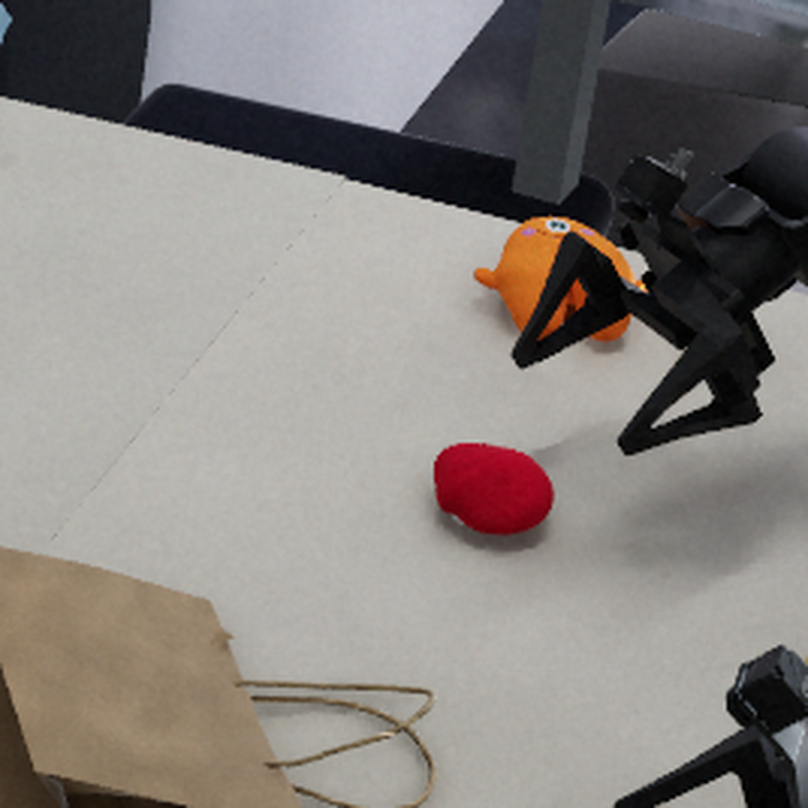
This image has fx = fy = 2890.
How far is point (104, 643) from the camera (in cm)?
143.3
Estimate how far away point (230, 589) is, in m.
1.57
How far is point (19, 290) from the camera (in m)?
1.84
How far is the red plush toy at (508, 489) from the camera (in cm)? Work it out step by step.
Actual size ≈ 6.7 cm
Edges: (434, 489), (554, 489)
Apparent size = 554 - 434 = 120 px
Depth = focal length * actual size / apparent size = 2890 * 6.7 / 120 = 161.4 cm
